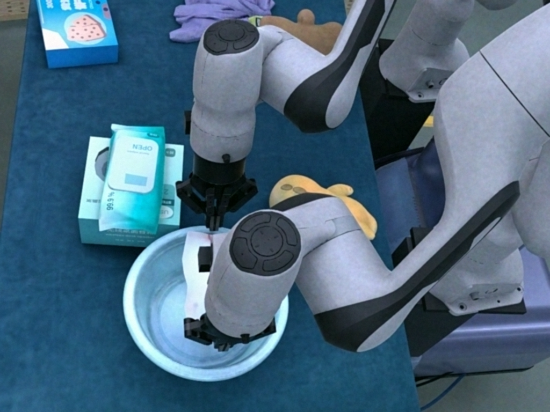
Question: Q: distance between the teal wipes pack at (131,170) and the spot at (89,34)?
Answer: 0.39 metres

Question: In the actual world, the spot at (311,163) is how far from the spot at (154,205)?
Answer: 0.38 metres

Question: Estimate depth: the teal wipes pack at (131,170).
Answer: 1.04 metres

Question: what is the distance from camera to the spot at (272,12) minus the distance to the spot at (154,205)
Answer: 0.46 metres

Question: What distance separates the spot at (132,184) from the camera?
Answer: 1.03 metres

Question: please estimate depth for the spot at (311,163)
Answer: 1.29 metres

Question: Compute the depth of the spot at (417,317) in camera coordinates.
Answer: 1.25 metres

